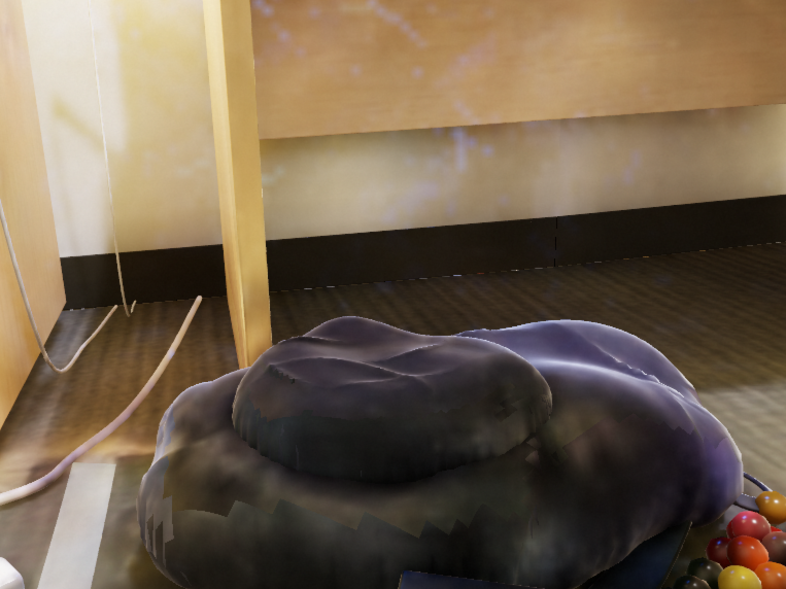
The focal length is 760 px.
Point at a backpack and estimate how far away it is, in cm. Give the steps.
Pixel: (607, 432)
Endpoints: (151, 466), (753, 477)
Span in pixels = sqrt((753 - 151)**2 + (477 - 466)**2) = 602 px
Actual span ~ 47.7 cm
Depth = focal length * actual span / span in pixels = 760 * 47.7 / 602 = 60.2 cm
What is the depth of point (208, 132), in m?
1.349
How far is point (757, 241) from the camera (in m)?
1.567
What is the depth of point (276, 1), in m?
1.192
